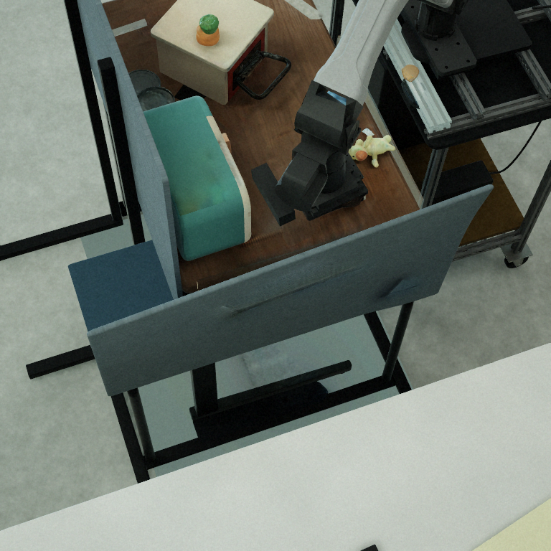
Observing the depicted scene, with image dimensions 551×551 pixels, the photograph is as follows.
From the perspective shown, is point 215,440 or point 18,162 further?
point 18,162

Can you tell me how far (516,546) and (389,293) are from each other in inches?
21.97

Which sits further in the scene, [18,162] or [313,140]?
[18,162]

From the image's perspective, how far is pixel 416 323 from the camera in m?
2.218

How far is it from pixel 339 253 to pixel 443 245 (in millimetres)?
248

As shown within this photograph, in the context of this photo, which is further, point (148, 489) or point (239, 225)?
point (239, 225)

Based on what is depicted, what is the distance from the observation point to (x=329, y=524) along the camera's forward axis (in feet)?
4.191

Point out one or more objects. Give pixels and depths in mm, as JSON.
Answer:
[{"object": "yellow plush duck toy", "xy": [363, 151], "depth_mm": 1604}]

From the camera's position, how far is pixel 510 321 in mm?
2226

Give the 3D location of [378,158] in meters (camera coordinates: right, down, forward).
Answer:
(0.167, -0.190, 1.629)

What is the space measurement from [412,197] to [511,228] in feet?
2.043

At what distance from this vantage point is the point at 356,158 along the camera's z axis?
1.614 meters

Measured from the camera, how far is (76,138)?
2434mm

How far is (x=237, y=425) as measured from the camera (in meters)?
2.088

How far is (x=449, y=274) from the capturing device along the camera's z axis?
2280 mm

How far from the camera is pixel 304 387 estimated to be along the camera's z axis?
2.131 m

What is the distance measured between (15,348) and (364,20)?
120.4cm

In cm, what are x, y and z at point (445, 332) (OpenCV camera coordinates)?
(37.2, 12.5, 221.0)
